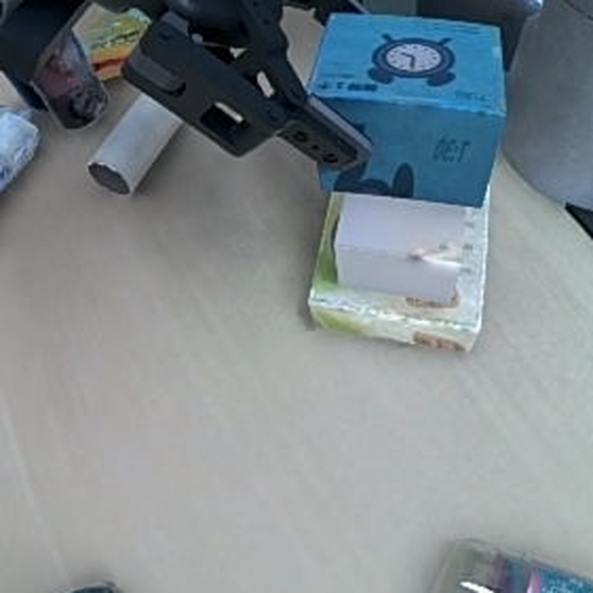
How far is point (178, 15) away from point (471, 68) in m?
0.12

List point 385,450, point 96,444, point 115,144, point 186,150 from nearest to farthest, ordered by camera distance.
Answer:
point 385,450 < point 96,444 < point 115,144 < point 186,150

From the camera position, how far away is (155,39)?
138mm

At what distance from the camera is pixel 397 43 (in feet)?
0.66

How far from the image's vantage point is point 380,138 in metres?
0.21

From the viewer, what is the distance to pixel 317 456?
0.27m

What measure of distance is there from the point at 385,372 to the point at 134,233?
214mm

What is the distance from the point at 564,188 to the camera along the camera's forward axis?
305 millimetres

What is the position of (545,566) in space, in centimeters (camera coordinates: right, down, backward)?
(12.0, 12.6, -18.6)

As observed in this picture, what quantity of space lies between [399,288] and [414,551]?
144 millimetres

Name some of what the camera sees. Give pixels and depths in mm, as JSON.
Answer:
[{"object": "white box", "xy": [393, 252], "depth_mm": 228}, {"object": "blue box", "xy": [433, 91], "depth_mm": 184}]

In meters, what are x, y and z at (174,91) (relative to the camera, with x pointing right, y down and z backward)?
(-0.043, -0.073, -0.159)

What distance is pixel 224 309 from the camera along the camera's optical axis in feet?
1.04

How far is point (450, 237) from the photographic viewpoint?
22.7cm

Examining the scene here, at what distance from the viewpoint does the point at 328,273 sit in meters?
0.28

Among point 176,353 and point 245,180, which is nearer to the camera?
point 176,353

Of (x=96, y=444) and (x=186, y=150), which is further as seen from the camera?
(x=186, y=150)

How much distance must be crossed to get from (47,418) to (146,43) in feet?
0.86
